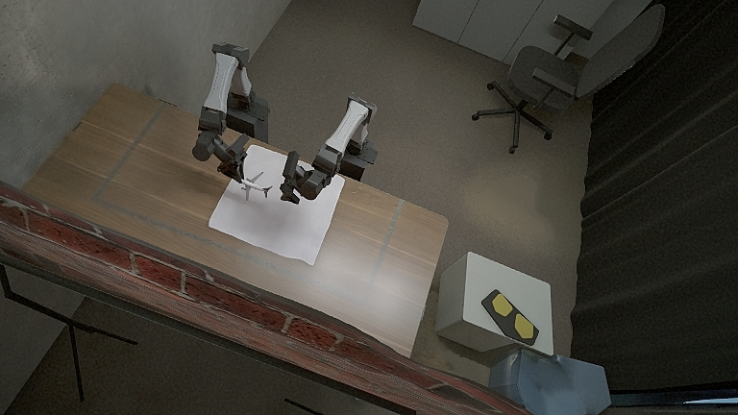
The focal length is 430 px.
**Of the surface at [375, 316] and the white box at [461, 316], which lies nearer to the camera? Tell me briefly.**
The surface at [375, 316], it seems.

**Depth reading at the surface at [495, 208] (feet)? Tell me briefly.**
9.5 feet.

**How far does the surface at [269, 202] lie from the point of view of this shot (feet)? Answer in a sentence.**
That's 5.4 feet.

**closer one? the surface at [718, 288] / the surface at [38, 143]
Tell me briefly.**
the surface at [38, 143]

**Checking: how far is the surface at [54, 150] from the surface at [375, 316] (feet)? Tell me briefly.**
Straight line: 4.3 feet.

**depth of the surface at [54, 150]
(Unit: feet) Tell me briefly.**
About 5.1 feet.

**Find the distance between the white box at [461, 316] and the surface at [495, 208]. (Unit: feet) Tell me briefly.**
Estimated: 3.4 feet.

**If I'm looking through this camera, how far away is the surface at [31, 123] (feet)? Tell me briefly.**
About 4.7 feet.

